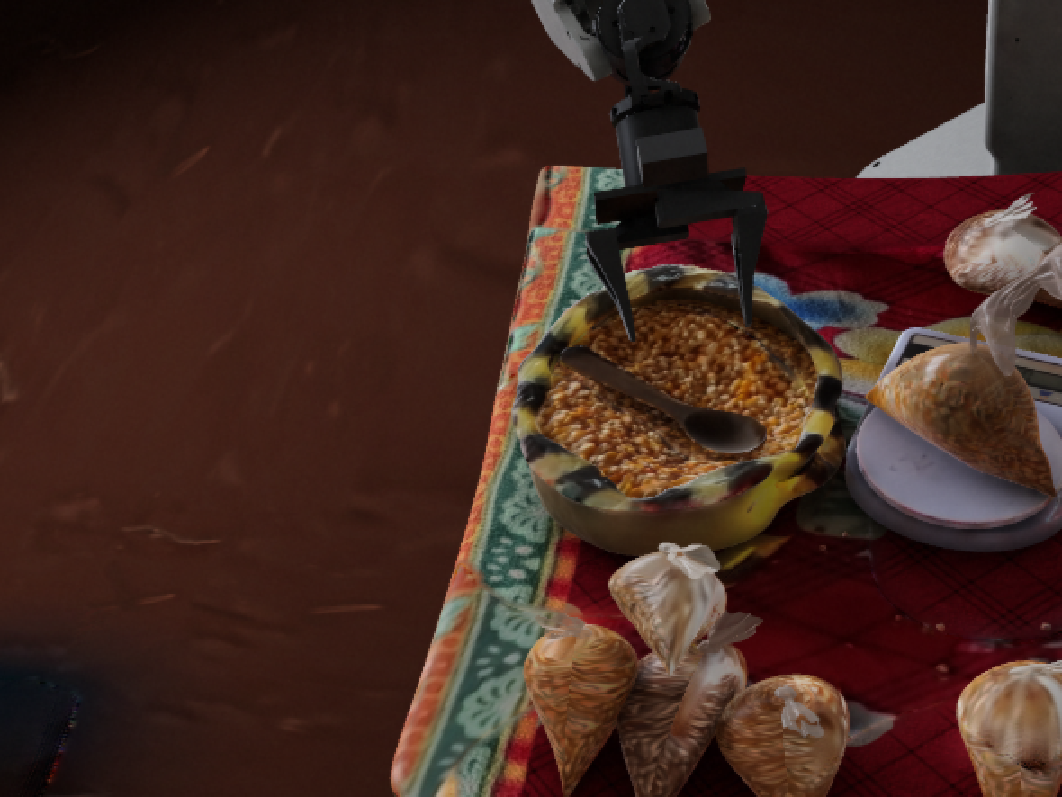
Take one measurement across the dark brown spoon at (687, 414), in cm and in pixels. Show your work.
Physical span ≈ 17.6 cm
Edge pixels: (560, 360), (761, 446)
Apparent span = √((761 − 560)² + (446 − 360)²) = 219 px
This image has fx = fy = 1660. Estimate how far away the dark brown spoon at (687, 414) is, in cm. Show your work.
Distance from the camera = focal length × physical span / apparent span = 1660 × 17.6 / 219 = 133.4 cm
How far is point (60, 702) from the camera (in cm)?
222.8
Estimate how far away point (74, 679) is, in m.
2.254
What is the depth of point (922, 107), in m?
2.811
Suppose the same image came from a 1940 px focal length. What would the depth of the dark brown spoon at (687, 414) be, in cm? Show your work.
Distance from the camera = focal length × physical span / apparent span = 1940 × 17.6 / 219 = 155.9 cm
